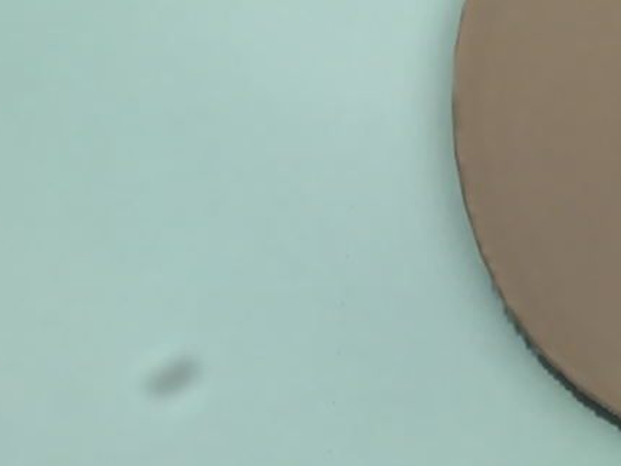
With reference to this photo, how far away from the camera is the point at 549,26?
0.125 m

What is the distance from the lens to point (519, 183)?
123mm

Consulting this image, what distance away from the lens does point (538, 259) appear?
0.398 feet

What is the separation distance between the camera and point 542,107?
0.124m

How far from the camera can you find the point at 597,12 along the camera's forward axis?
0.407ft

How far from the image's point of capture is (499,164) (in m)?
0.123

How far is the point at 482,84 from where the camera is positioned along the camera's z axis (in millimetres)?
125

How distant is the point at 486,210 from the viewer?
123mm

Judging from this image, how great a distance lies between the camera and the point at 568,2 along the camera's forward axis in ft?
0.409
